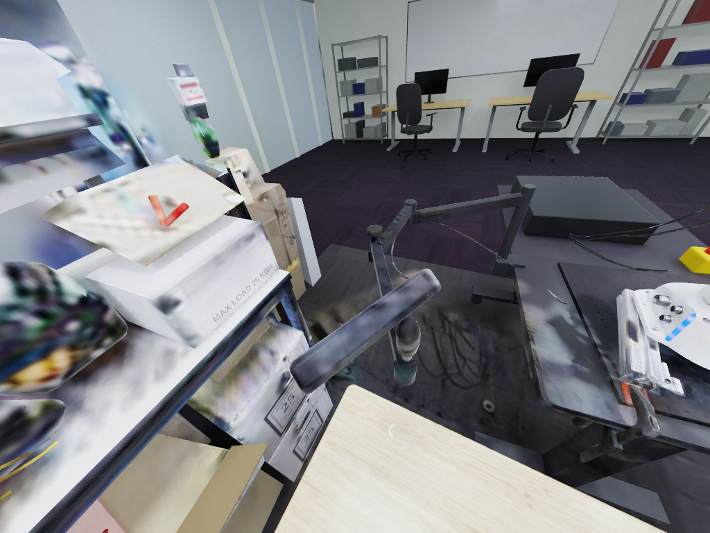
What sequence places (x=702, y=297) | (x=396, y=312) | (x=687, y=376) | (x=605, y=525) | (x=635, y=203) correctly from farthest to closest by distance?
(x=635, y=203), (x=687, y=376), (x=702, y=297), (x=605, y=525), (x=396, y=312)

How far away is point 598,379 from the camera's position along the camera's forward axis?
0.511 m

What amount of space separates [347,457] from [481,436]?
0.803 metres

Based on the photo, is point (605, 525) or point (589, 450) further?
point (589, 450)

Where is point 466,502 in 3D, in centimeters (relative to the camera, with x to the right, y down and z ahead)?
(20.0, 42.1, 41.5)

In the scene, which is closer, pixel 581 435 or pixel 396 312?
pixel 396 312

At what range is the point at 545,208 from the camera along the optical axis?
0.901 metres

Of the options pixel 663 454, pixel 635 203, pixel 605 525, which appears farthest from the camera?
pixel 635 203

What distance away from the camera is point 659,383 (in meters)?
0.455

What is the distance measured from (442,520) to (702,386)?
0.595 m

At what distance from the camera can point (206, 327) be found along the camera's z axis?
0.578m

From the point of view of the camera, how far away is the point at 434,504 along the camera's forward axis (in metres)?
0.416

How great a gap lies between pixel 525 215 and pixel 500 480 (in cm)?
90.3

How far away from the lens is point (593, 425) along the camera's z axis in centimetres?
66.9

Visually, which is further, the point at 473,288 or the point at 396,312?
the point at 473,288

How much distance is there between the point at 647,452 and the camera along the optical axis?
56.6 centimetres

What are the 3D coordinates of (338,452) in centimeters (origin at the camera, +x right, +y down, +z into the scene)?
(-3.6, 39.0, 48.8)

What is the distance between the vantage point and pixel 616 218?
31.66 inches

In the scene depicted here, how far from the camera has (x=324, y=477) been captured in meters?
0.459

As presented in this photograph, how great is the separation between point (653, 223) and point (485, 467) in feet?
3.162

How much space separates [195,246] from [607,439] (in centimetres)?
103.1

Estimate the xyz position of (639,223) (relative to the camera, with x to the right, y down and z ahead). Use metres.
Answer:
(0.958, -0.146, 0.781)

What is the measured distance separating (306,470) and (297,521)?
0.070 metres
